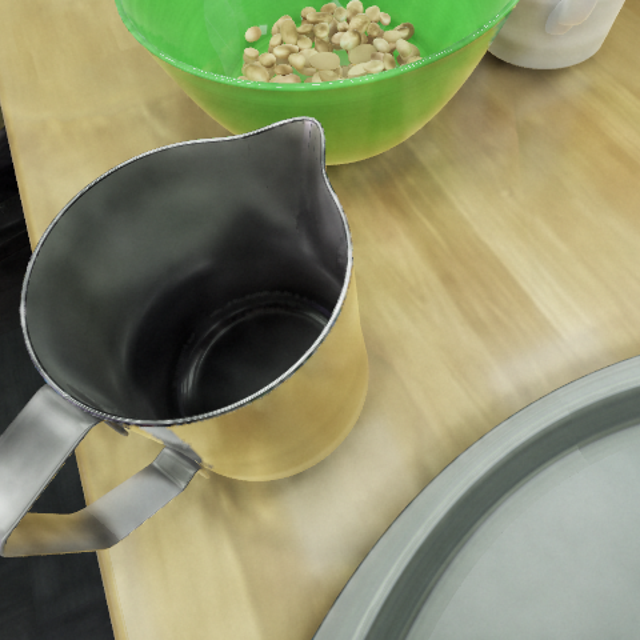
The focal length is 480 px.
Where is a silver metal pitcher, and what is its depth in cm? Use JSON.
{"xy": [186, 264], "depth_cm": 15.1}
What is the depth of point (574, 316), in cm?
17.7
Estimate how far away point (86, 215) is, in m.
0.112
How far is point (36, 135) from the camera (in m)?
0.247
